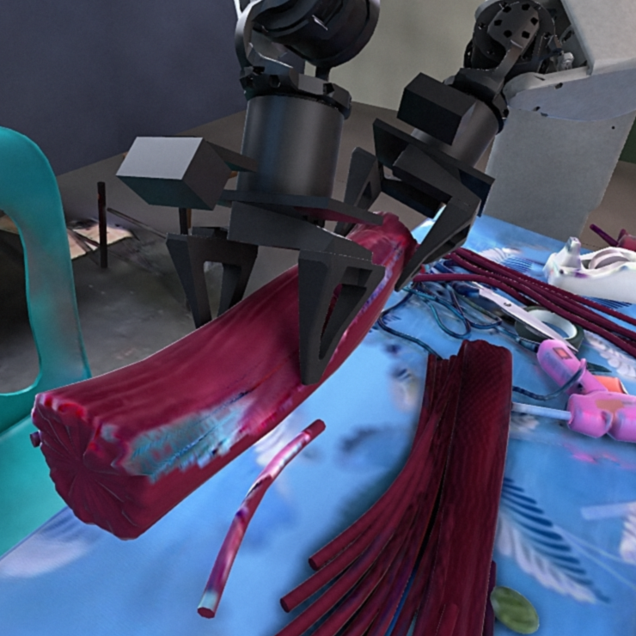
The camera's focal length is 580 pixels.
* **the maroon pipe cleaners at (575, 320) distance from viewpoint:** 55.7 centimetres.
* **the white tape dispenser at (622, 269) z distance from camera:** 61.7 centimetres.
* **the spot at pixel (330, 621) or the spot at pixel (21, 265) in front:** The spot at pixel (330, 621).
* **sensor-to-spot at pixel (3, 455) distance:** 76.2 centimetres.
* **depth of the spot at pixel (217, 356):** 31.1 centimetres.
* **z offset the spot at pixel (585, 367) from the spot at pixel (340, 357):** 12.9 centimetres.
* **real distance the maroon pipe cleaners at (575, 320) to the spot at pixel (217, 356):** 38.9 centimetres.
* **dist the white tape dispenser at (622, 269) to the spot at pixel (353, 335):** 40.2 centimetres.
